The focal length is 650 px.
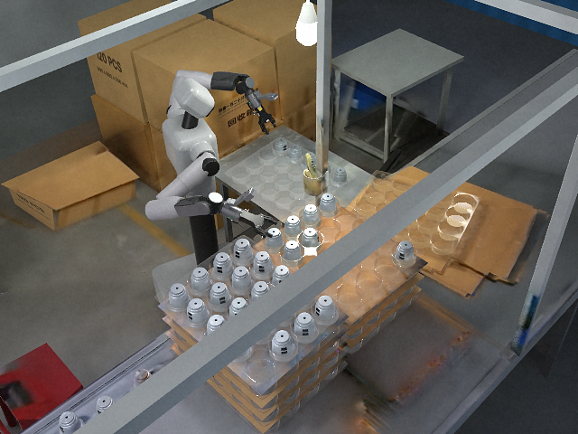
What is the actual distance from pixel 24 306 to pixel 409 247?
2.449 m

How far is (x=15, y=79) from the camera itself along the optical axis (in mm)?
1671

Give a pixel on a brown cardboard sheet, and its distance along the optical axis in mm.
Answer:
(458, 273), 2883 mm

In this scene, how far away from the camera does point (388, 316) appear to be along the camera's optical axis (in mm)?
2622

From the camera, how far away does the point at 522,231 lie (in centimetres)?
304.2

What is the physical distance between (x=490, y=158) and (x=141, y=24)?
1065 millimetres

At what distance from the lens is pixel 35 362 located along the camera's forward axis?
3047 millimetres

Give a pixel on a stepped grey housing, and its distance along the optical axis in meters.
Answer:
(226, 297), 2.316 meters

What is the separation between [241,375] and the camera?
2.134m

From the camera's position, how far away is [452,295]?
9.199ft

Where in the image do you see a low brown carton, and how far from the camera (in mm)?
(98,191), 4206 mm

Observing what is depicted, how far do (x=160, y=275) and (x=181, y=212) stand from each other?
1.104m

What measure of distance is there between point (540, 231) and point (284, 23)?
199.6 cm

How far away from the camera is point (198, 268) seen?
2388 millimetres

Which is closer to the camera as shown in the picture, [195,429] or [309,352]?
[309,352]

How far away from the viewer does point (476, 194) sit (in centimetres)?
325.7

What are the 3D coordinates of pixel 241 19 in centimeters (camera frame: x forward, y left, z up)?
(409.4, 29.9, 124.3)

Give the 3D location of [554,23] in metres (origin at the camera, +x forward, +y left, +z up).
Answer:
(1.762, -0.718, 0.525)

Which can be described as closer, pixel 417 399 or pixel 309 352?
pixel 309 352

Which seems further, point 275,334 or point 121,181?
point 121,181
